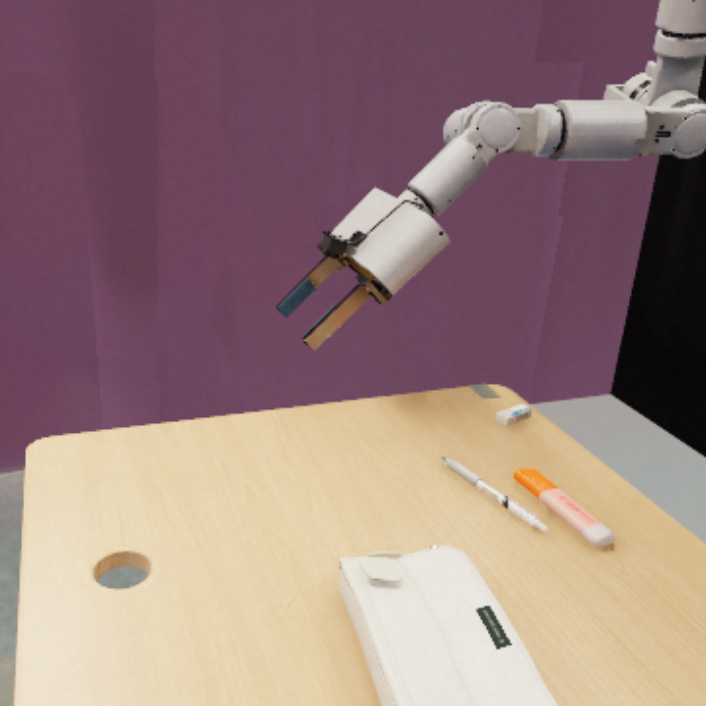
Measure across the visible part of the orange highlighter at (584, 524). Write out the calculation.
True size ≈ 7.8 cm
Edge pixels: (543, 490), (609, 544)
Size in the image = sqrt((609 - 543)^2 + (544 - 490)^2) = 85 px
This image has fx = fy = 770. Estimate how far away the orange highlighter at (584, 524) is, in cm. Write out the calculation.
Distance = focal length * true size / size in the image = 770 * 7.8 / 85 = 70.7 cm
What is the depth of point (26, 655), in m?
0.571
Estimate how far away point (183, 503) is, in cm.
75.0
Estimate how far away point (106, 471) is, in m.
0.802
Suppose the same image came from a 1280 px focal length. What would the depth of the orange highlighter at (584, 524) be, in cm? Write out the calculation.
Distance = focal length * true size / size in the image = 1280 * 7.8 / 85 = 117.5 cm
